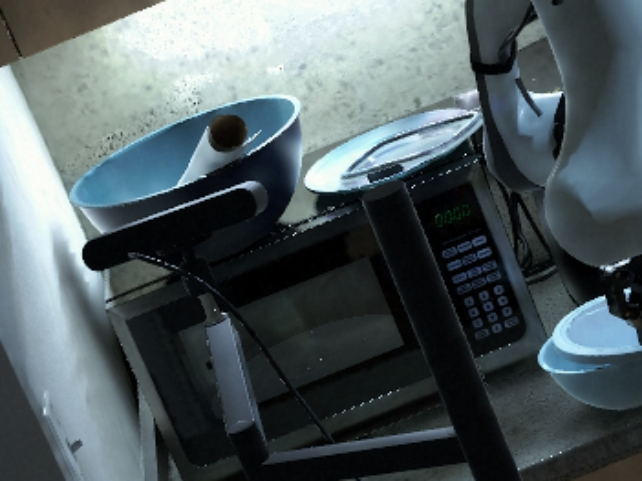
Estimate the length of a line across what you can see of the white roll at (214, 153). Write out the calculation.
Real size: about 4.1 cm
Edge pixels: (199, 142), (228, 163)
Size in the image = sqrt((228 - 199)^2 + (163 - 142)^2) = 36 px
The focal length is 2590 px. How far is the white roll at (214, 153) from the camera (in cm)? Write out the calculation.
Distance from the camera = focal length * real size / size in the image = 2590 * 4.1 / 36 = 295.0 cm
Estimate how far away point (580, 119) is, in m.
2.301
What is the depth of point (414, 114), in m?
3.330
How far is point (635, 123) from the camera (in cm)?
227.7
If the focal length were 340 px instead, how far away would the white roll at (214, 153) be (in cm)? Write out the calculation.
Distance from the camera = focal length * real size / size in the image = 340 * 4.1 / 36 = 38.7 cm
